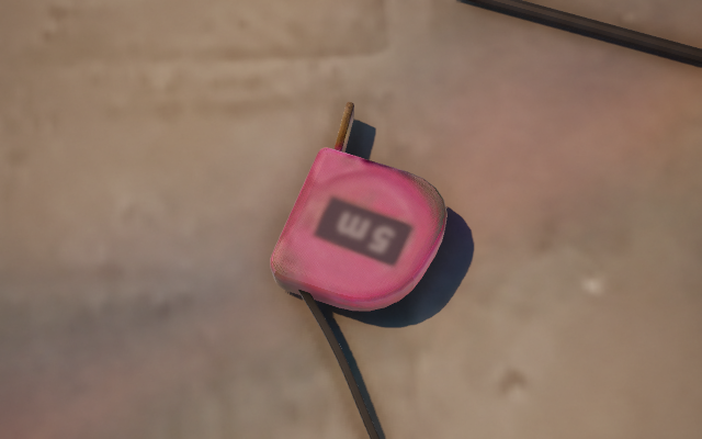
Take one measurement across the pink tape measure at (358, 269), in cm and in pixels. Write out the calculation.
True size ≈ 6.4 cm
Opposite edges: (276, 243), (413, 287)
Apparent size = sqrt((413 - 276)^2 + (287 - 243)^2) = 144 px
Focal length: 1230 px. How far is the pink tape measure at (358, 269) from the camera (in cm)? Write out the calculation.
Depth = focal length * true size / apparent size = 1230 * 6.4 / 144 = 54.7 cm
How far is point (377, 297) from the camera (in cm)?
54.0
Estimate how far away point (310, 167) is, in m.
0.56
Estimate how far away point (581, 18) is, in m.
0.60
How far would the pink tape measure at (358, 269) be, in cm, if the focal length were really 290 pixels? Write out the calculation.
Depth = focal length * true size / apparent size = 290 * 6.4 / 144 = 12.9 cm
